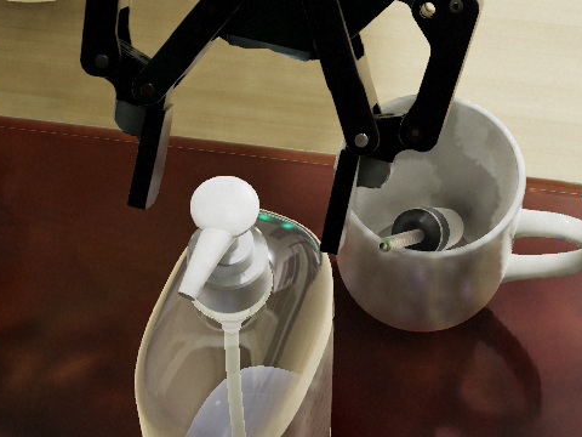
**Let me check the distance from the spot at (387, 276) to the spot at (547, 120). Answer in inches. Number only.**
13.0

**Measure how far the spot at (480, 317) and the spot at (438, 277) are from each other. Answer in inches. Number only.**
3.4

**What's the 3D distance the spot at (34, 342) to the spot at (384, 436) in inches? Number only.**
6.6

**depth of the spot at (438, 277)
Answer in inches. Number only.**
39.3

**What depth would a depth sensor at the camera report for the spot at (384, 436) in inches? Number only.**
41.4

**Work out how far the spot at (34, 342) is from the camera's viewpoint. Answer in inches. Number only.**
42.2

